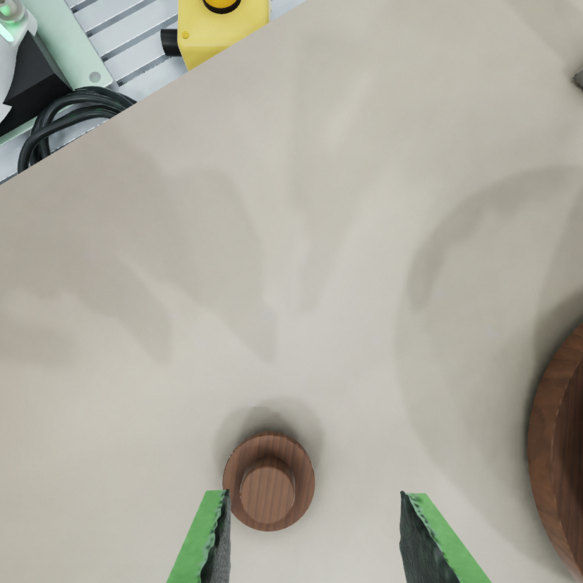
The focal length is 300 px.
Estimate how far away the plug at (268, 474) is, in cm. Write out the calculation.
Physical size ≈ 4.0 cm
Endpoints: (268, 431), (268, 531)
Size in pixels = 531 - 431 = 100 px
Depth = focal length * physical size / size in pixels = 300 * 4.0 / 100 = 12.0 cm
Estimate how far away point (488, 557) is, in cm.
13.3
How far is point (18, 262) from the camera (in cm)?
14.5
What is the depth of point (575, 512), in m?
0.118
